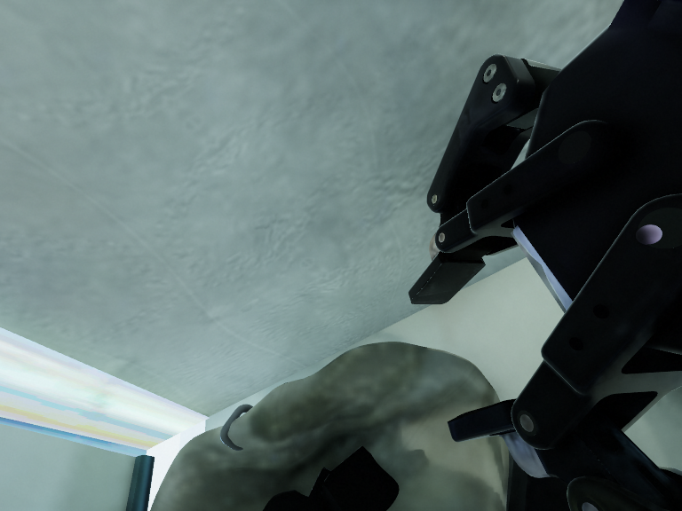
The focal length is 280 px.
### Please report the distance between the lens and point (162, 258).
Options: 27 cm | 8 cm | 14 cm | 51 cm
14 cm

### Of point (527, 254) and point (434, 484), which has the smaller depth?
Options: point (434, 484) | point (527, 254)
point (527, 254)

### Which is the closer of the two, point (127, 347) or point (554, 483)?
Options: point (127, 347) | point (554, 483)
point (554, 483)

### What is the depth value of point (223, 54)?
Options: 17 cm | 10 cm
10 cm

### what depth is point (167, 186) at
Options: 18 cm | 27 cm | 12 cm
12 cm

### Taking depth into account, what's the distance between point (434, 484) and point (527, 254)?
Options: 12 cm | 17 cm
12 cm

